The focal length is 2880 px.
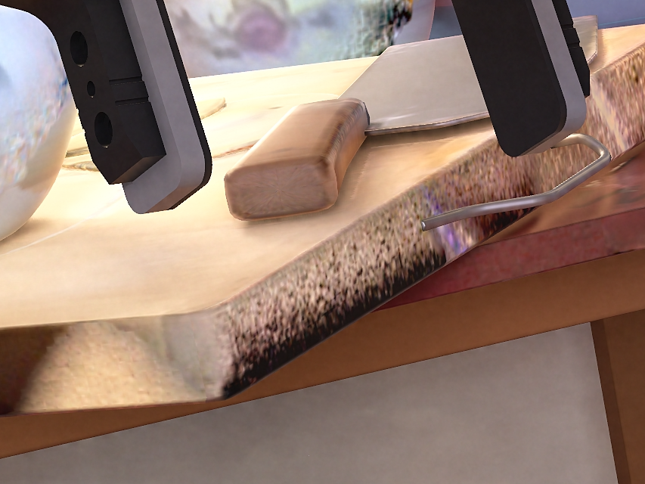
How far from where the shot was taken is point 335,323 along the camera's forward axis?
0.823m

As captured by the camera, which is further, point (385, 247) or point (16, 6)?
point (385, 247)

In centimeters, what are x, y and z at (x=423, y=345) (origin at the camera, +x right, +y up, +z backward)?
(3.9, -4.0, -111.1)

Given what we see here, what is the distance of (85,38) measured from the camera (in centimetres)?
52.4

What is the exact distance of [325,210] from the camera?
0.867 metres

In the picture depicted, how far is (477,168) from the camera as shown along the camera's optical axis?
920 mm

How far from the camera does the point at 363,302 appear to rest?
840 mm

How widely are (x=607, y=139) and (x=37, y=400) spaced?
0.991 ft

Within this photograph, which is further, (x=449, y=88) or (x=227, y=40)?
(x=227, y=40)

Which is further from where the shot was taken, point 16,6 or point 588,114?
point 588,114

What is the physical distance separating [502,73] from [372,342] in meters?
0.533

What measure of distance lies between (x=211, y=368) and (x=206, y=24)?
0.491 metres

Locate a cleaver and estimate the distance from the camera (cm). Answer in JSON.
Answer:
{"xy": [287, 184], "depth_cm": 86.1}

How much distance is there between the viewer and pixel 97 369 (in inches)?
30.75

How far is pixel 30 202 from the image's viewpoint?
90.0 centimetres

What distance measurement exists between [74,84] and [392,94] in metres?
0.510

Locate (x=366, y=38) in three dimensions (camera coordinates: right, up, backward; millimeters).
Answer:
(19, 87, -1239)

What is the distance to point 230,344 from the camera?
0.768 m
